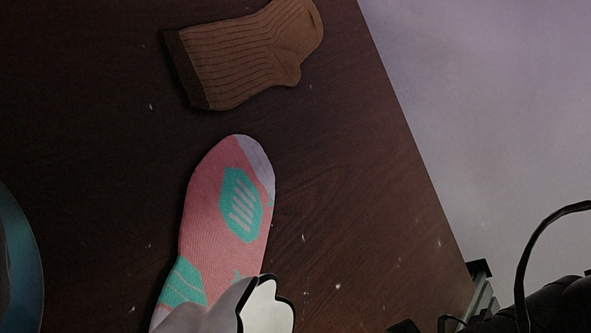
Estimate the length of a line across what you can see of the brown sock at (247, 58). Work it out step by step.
True size ≈ 8.1 cm
Opposite edges: (237, 18), (257, 92)
Size in the image = √((257 - 237)² + (92 - 18)²) = 77 px
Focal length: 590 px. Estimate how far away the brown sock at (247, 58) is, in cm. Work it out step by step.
Distance from the camera = focal length · true size / size in the image = 590 · 8.1 / 77 = 62.1 cm
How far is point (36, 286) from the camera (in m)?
0.198
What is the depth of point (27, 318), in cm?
19.1
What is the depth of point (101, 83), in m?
0.431
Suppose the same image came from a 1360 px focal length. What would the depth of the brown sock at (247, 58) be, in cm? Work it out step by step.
Distance from the camera = focal length · true size / size in the image = 1360 · 8.1 / 77 = 143.1 cm
